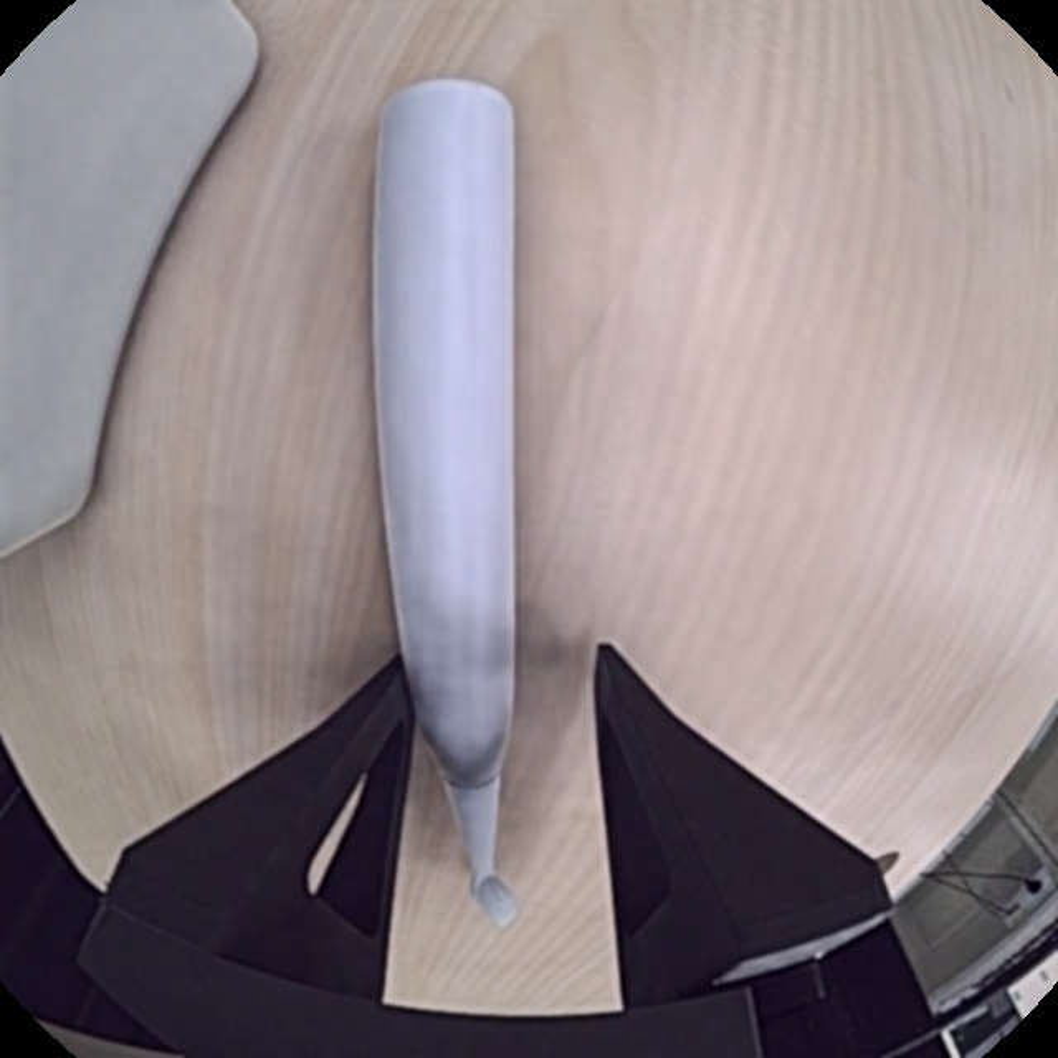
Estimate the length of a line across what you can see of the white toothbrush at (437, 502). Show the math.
Physical span: about 2.3 cm
Opposite edges: (383, 502), (512, 502)
Span in the image = 512 - 383 = 129 px
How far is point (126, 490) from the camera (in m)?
0.099
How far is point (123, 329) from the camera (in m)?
0.079
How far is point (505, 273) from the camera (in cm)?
7.1
